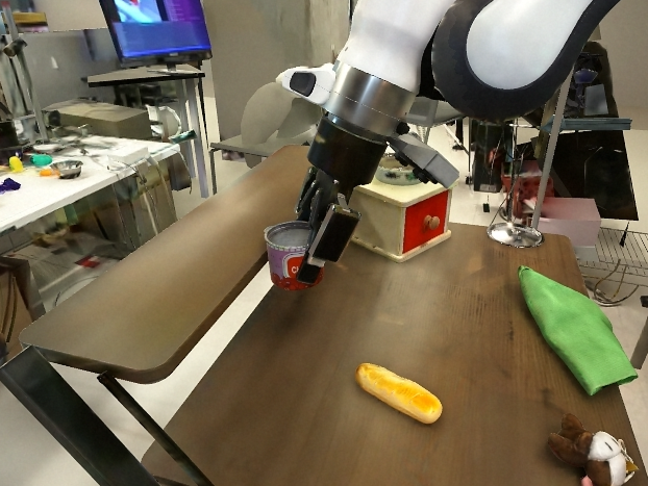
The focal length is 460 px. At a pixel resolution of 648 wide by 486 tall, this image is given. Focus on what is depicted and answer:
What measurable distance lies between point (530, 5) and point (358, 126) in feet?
0.563

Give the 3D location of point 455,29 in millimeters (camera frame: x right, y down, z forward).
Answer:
(94, -153, 331)

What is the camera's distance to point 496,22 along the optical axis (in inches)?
12.43

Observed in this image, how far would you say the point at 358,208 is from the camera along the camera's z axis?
0.788 m

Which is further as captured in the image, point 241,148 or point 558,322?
point 241,148

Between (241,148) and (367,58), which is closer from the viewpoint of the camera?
(367,58)

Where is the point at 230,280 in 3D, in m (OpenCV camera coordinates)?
(-0.095, 0.038, 0.474)

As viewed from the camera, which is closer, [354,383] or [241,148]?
[354,383]

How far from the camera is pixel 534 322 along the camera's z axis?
0.614 m

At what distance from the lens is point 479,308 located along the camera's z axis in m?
0.643

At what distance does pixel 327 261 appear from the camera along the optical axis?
76.2 centimetres

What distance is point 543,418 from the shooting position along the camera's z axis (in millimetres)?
473

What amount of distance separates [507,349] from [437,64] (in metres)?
0.370

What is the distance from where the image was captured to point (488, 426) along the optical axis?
0.466 meters

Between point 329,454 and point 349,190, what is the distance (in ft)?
0.837

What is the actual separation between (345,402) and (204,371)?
3.785ft

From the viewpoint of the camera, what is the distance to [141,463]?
43.4cm
